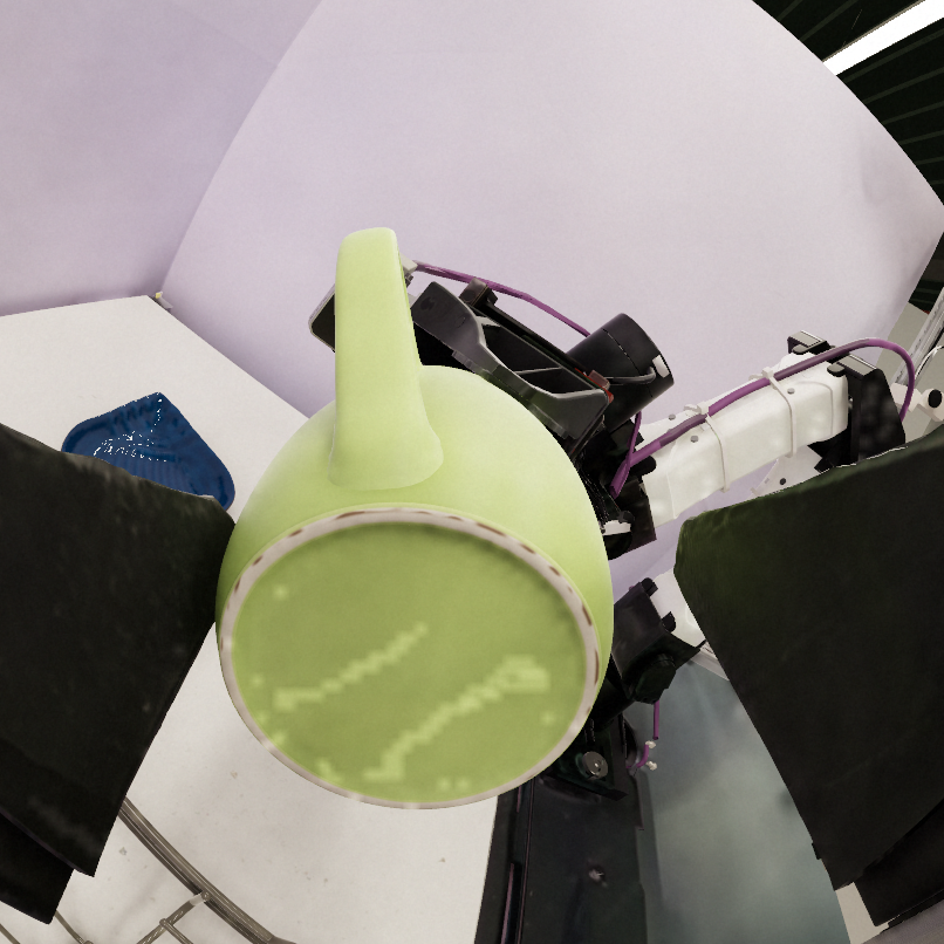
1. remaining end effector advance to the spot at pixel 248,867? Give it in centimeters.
0.6 cm
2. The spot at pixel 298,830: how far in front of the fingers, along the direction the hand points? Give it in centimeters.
4.3 cm
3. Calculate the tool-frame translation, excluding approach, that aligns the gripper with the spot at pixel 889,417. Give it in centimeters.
33.8 cm right and 7.8 cm down
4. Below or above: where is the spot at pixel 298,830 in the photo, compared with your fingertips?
below
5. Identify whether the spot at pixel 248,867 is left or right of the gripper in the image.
left
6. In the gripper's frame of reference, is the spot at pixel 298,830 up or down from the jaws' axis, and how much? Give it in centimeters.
29.1 cm down
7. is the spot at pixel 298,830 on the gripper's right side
no
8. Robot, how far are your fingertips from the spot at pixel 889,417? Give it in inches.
15.8 in
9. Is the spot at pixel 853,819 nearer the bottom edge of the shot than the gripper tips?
yes
